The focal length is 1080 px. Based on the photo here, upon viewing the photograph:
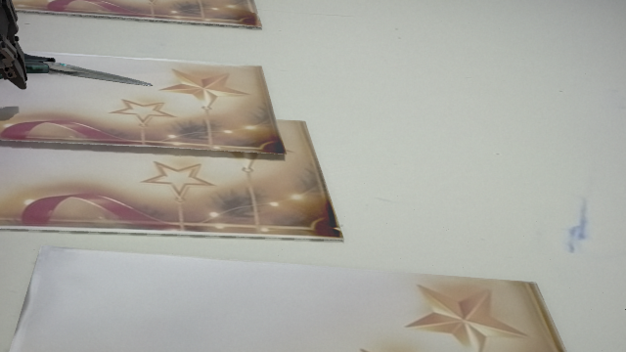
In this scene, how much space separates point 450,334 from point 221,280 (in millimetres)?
219

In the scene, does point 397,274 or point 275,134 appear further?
point 275,134

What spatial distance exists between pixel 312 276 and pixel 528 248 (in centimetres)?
25.5

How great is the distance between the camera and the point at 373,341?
96.1cm

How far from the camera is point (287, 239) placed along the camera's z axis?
1103 millimetres

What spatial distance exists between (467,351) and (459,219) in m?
0.247

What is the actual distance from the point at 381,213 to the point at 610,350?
0.958 ft

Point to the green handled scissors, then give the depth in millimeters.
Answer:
[44, 65], 1373 millimeters

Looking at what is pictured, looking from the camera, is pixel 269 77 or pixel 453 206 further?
pixel 269 77

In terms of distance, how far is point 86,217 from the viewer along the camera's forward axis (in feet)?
3.555

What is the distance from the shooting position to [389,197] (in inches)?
47.71

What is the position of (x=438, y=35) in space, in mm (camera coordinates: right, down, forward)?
(199, -223, 1710)

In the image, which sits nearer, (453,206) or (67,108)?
(453,206)

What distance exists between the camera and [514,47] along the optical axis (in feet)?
5.605

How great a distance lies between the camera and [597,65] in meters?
1.686

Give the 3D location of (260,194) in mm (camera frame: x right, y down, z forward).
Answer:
(-57, 20, 1173)

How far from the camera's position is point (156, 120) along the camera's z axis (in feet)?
4.230

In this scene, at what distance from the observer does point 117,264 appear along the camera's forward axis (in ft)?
3.336
